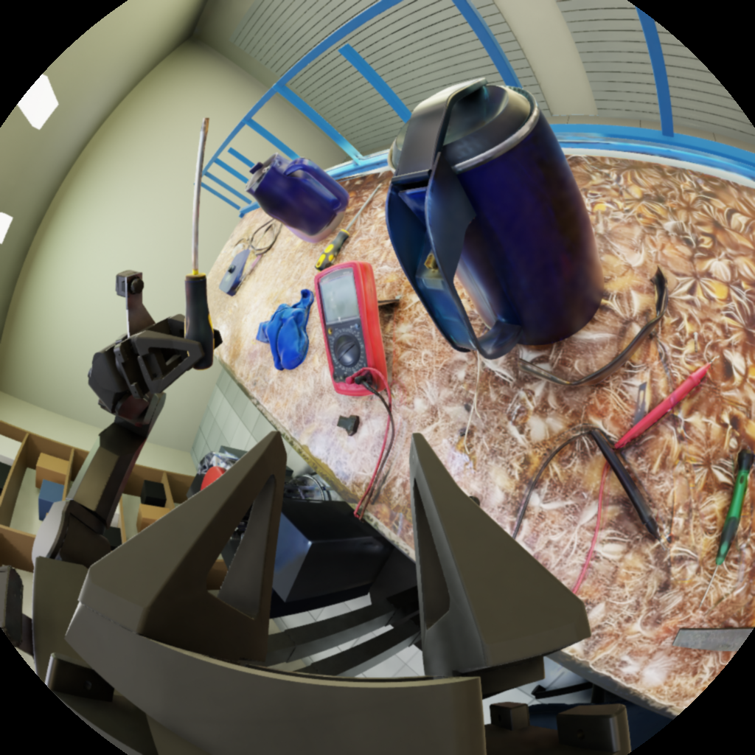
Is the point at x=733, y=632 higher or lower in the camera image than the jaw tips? Lower.
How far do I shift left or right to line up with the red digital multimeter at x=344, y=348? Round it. Left by 3 cm.
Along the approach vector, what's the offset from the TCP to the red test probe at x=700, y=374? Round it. 7 cm.
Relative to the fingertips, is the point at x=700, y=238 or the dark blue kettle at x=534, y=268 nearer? The dark blue kettle at x=534, y=268.
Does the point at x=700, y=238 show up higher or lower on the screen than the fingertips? Higher.
